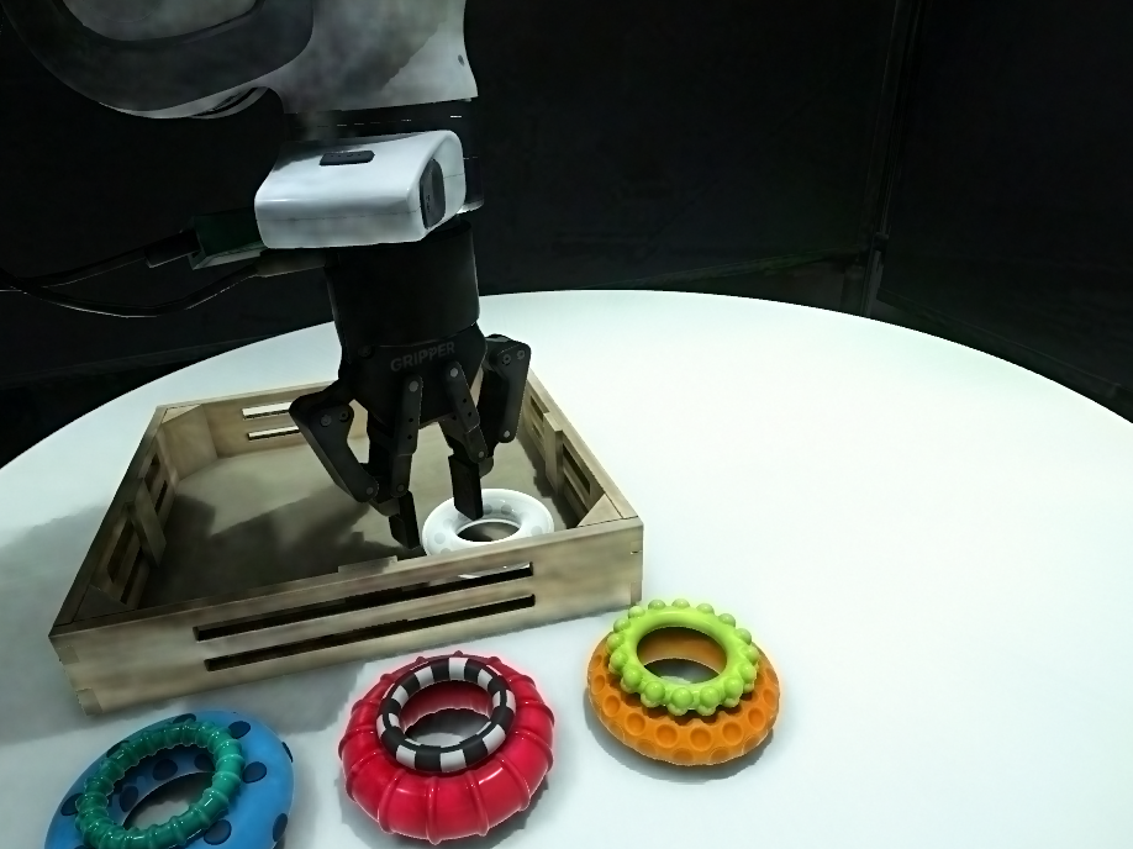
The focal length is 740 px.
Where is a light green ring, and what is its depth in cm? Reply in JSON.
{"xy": [622, 655], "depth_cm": 33.7}
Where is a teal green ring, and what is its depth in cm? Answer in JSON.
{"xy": [188, 734], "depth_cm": 32.0}
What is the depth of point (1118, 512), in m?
0.466
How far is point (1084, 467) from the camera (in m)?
0.516
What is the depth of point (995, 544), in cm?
44.7
